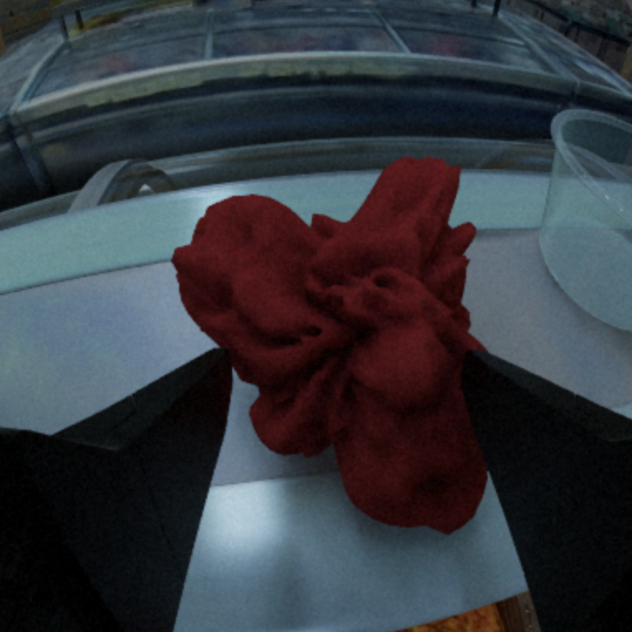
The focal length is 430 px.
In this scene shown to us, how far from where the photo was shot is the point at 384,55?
1.452 meters

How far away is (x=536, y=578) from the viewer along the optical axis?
65 millimetres

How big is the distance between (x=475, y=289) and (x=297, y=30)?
1841 mm

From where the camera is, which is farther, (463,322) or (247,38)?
(247,38)

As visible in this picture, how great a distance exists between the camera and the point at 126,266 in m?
0.234

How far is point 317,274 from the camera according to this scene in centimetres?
12.6

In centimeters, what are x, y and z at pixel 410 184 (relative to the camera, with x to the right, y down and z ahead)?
(3.2, -4.5, 14.0)

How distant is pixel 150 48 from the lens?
151.1 centimetres

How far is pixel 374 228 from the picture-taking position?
0.444ft

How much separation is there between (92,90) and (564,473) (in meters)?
1.808

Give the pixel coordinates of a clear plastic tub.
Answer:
(617, 257)

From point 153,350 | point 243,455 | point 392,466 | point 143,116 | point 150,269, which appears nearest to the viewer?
point 392,466

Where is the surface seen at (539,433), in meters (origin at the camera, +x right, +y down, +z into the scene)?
(0.042, 0.021, 0.070)

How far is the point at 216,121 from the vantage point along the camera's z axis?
161.2 cm

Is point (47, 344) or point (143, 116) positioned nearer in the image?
point (47, 344)

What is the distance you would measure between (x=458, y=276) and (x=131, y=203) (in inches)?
9.17

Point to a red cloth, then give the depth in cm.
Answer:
[281, 289], 12.2 cm

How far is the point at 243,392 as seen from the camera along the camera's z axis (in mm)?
189

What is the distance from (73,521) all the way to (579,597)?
0.079 meters
